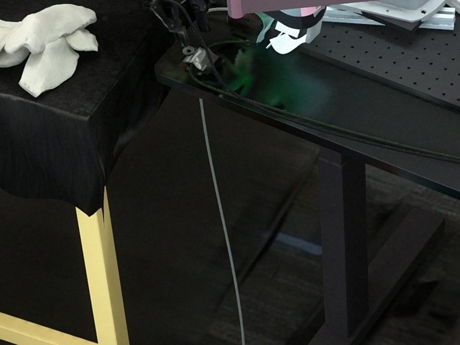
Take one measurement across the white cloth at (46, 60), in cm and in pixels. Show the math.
Actual span ≈ 11.9 cm
Endpoints: (36, 13), (53, 88)
Span in the image = √((53 - 36)² + (88 - 13)²) = 77 px
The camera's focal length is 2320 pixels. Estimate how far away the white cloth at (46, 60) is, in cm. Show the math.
Depth = focal length · actual span / span in the image = 2320 · 11.9 / 77 = 358.5 cm
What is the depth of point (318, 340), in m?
4.288
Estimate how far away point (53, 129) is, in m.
3.567
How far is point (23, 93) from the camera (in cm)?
357.2
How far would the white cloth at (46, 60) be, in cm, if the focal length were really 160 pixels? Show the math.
Depth = focal length · actual span / span in the image = 160 · 11.9 / 77 = 24.7 cm
